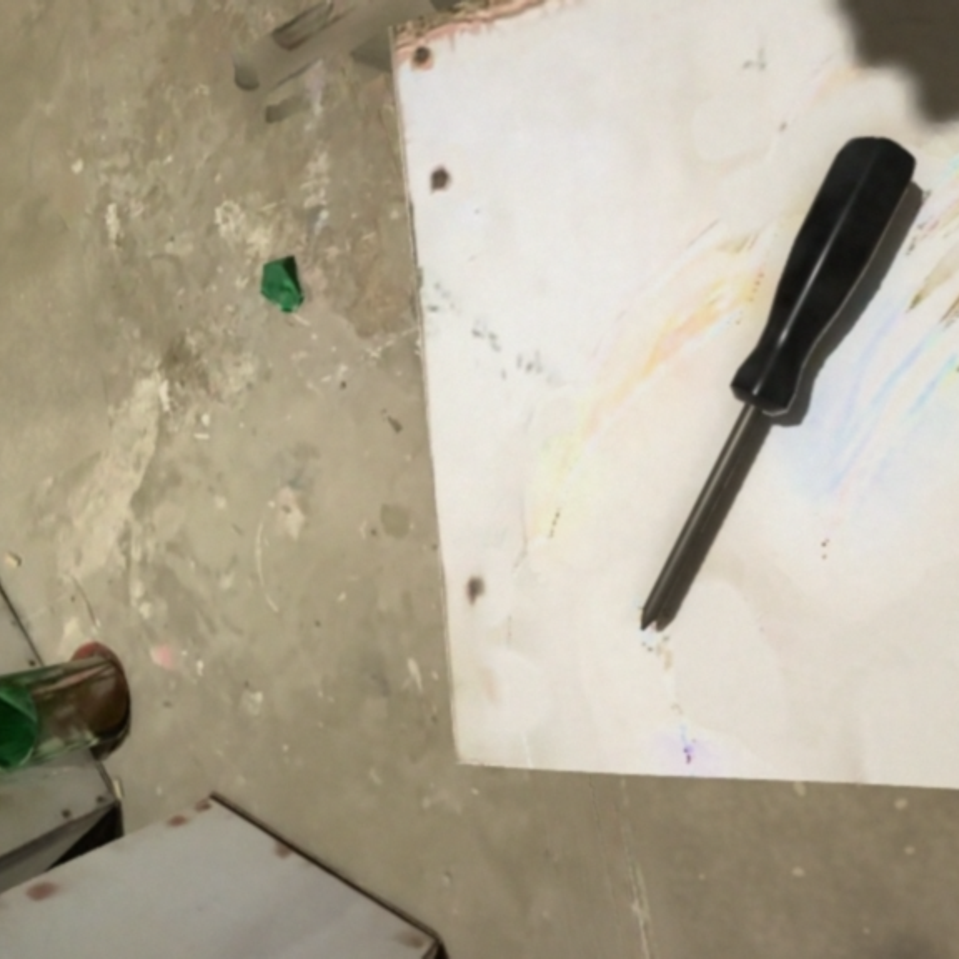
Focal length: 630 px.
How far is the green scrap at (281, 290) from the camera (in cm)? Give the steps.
True size ≈ 5.2 cm
Opposite edges: (273, 261), (288, 312)
Size in pixels = √((288 - 273)² + (312 - 261)²) = 53 px
Depth = focal length × true size / size in pixels = 630 × 5.2 / 53 = 61.8 cm
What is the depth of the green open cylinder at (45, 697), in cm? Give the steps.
True size ≈ 10.0 cm
Opposite edges: (36, 667), (62, 753)
Size in pixels = √((62 - 36)² + (753 - 667)²) = 90 px
Depth = focal length × true size / size in pixels = 630 × 10.0 / 90 = 70.0 cm
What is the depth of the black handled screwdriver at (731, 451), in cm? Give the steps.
True size ≈ 17.1 cm
Opposite edges: (642, 630), (888, 138)
Size in pixels = √((888 - 642)² + (630 - 138)²) = 550 px
Depth = focal length × true size / size in pixels = 630 × 17.1 / 550 = 19.6 cm
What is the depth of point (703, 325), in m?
0.227
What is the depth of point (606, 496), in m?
0.239
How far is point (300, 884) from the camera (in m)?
0.625
